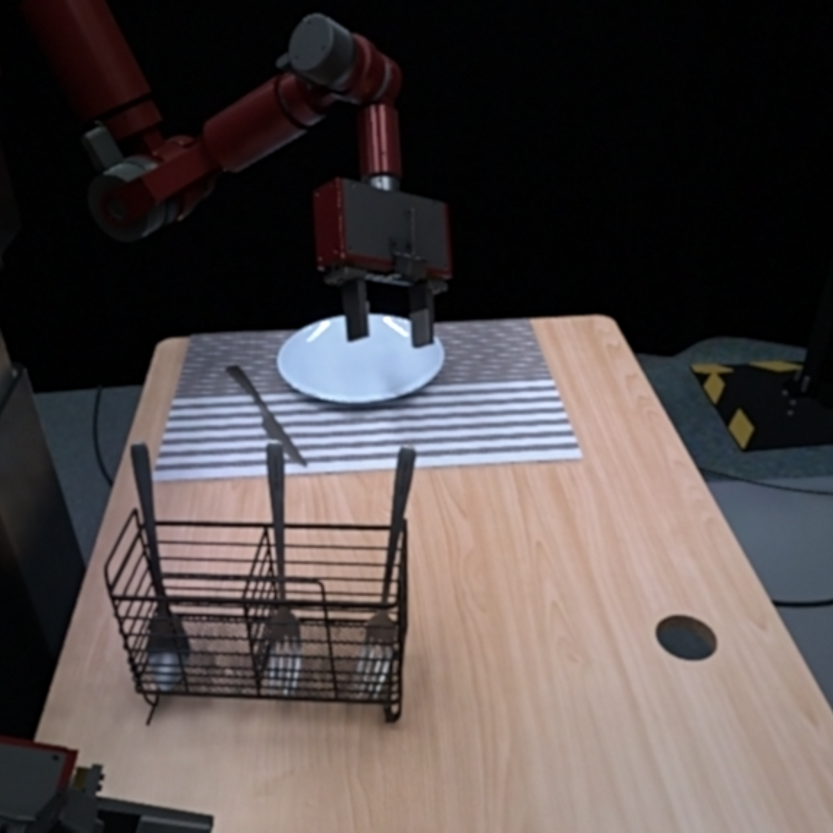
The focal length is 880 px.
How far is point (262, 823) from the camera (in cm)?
60.2
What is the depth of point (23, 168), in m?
1.922
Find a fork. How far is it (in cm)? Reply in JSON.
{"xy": [407, 456], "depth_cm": 64.0}
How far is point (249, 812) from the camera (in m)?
0.609
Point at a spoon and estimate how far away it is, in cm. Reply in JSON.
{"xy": [145, 499], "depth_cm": 66.1}
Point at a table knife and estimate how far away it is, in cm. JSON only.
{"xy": [281, 436], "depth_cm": 96.1}
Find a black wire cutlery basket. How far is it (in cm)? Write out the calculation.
Location: (399, 612)
Edge pixels: (114, 617), (408, 613)
Apparent size = √((408 - 114)² + (617 - 613)²) = 294 px
Actual size ≈ 20.5 cm
Depth = focal length × actual size / apparent size = 880 × 20.5 / 294 = 61.4 cm
